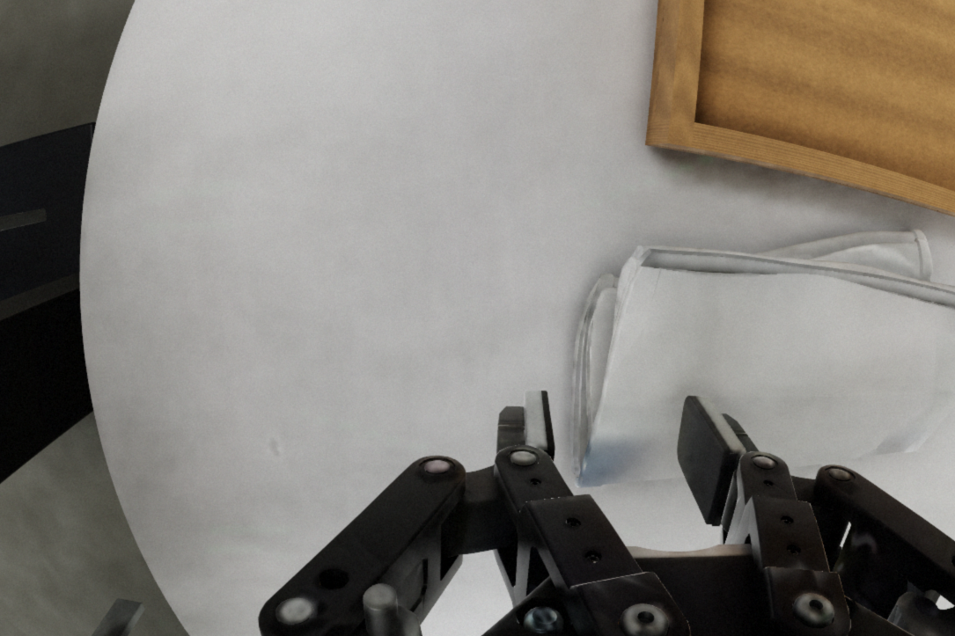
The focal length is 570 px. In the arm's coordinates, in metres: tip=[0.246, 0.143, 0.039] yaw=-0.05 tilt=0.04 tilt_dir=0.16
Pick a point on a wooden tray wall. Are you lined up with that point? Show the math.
Wooden tray wall: at (945, 201)
Where the gripper would land: (606, 412)
Offset right in the image ≈ 0.133 m
Offset up in the image ≈ 0.081 m
Image right, in the arm's axes = (cos(yaw), sin(yaw)) = (cos(-0.05), sin(-0.05)) = (0.999, -0.050)
Image up, in the arm's axes = (-sin(yaw), cos(yaw)) = (0.050, 0.999)
Move = offset right * image right + offset up * image up = 0.133 * (0.999, -0.050) + 0.081 * (0.050, 0.999) = (0.137, 0.074) m
Goal = tip + move = (0.246, 0.143) + (0.137, 0.074) = (0.383, 0.217) m
Distance to move = sqrt(0.137^2 + 0.074^2) = 0.156 m
Lined up (within 0.02 m)? 0.156 >= 0.02, so no
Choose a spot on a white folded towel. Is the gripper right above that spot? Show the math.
White folded towel: at (855, 362)
Where the gripper would land: (606, 412)
Offset right in the image ≈ 0.086 m
Offset up in the image ≈ 0.020 m
Image right, in the arm's axes = (cos(yaw), sin(yaw)) = (cos(-0.05), sin(-0.05)) = (0.999, -0.050)
Image up, in the arm's axes = (-sin(yaw), cos(yaw)) = (0.050, 0.999)
Move = offset right * image right + offset up * image up = 0.086 * (0.999, -0.050) + 0.020 * (0.050, 0.999) = (0.087, 0.016) m
Goal = tip + move = (0.246, 0.143) + (0.087, 0.016) = (0.333, 0.159) m
Distance to move = sqrt(0.087^2 + 0.016^2) = 0.088 m
Lined up (within 0.02 m)? 0.088 >= 0.02, so no
